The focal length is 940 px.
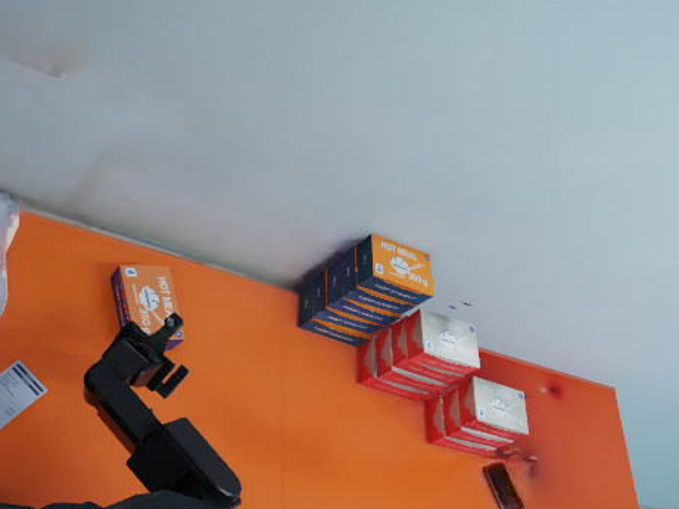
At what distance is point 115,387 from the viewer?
156.7cm

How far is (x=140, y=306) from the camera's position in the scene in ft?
6.39

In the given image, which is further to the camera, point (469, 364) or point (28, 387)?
point (469, 364)

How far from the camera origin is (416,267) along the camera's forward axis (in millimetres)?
2135

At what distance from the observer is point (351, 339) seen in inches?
89.99

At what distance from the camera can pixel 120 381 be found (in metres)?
1.57

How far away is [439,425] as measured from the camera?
2.31m

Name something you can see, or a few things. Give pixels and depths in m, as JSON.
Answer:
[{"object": "navy food box", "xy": [348, 258], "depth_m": 2.145}, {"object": "red food box", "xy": [423, 346], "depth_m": 2.118}]

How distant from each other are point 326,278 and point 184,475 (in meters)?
0.77

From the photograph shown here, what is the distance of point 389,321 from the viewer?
7.293 feet

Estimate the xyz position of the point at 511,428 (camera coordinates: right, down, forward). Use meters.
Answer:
(0.419, 0.424, 2.252)

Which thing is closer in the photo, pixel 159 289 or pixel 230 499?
pixel 230 499

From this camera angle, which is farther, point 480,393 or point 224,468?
point 480,393

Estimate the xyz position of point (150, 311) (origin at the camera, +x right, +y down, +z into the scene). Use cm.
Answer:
(-38.9, 11.8, 195.7)

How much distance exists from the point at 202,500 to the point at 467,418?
91.8 cm

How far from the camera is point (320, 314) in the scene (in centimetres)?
219.0

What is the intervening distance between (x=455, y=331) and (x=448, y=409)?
0.22m

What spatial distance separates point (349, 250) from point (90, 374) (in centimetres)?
75.4
